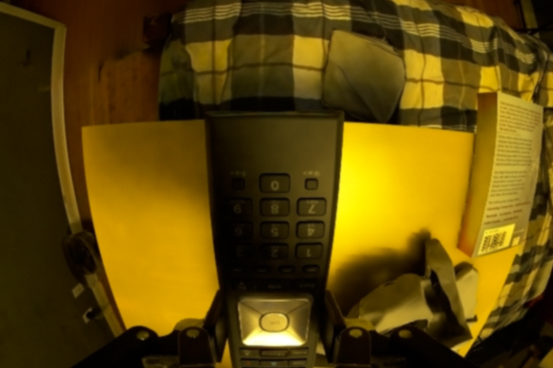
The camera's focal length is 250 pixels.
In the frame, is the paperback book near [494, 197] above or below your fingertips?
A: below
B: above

B

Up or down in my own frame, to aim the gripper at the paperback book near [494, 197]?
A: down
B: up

B

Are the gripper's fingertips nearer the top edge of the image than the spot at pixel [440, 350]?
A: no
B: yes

B

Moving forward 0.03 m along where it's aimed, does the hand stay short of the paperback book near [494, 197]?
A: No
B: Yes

B

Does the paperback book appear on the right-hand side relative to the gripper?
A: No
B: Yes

B

